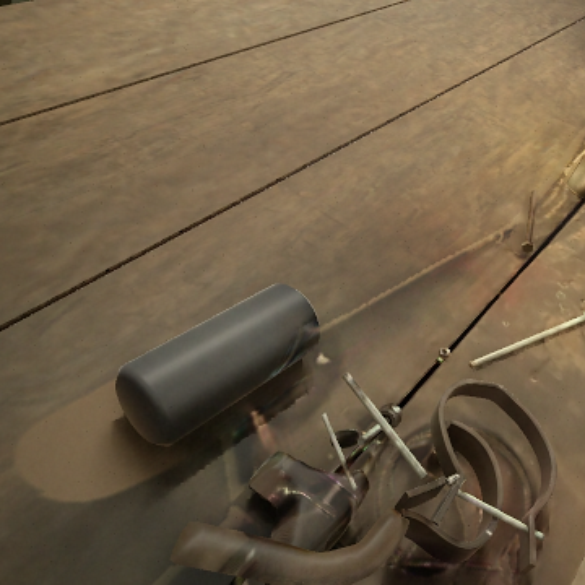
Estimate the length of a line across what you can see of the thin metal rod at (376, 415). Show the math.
Real size ≈ 7.1 cm
Edge pixels: (344, 374), (423, 476)
Size in pixels = √((423 − 344)² + (476 − 374)²) = 129 px
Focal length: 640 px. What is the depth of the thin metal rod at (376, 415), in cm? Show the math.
Depth = focal length × real size ÷ size in pixels = 640 × 7.1 ÷ 129 = 35.2 cm
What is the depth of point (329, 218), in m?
0.55
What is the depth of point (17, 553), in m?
0.31
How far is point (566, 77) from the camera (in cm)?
92.1
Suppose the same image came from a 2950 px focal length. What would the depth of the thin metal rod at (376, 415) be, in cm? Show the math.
Depth = focal length × real size ÷ size in pixels = 2950 × 7.1 ÷ 129 = 162.4 cm
